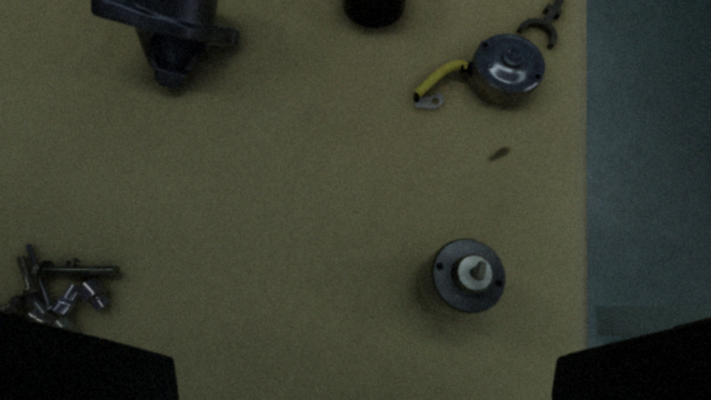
* **direct distance the long bolt at (44, 268)–the point at (603, 92):** 150.1cm.
* **the long bolt at (44, 268) depth from viewpoint:** 31.7cm.
* **the point at (303, 21) observed depth:** 40.7cm.
* **more remote of the point at (603, 92) and the point at (88, 115):** The point at (603, 92).
* **the point at (73, 132) observed depth:** 36.9cm.
* **the point at (602, 209) camera depth:** 113.0cm.
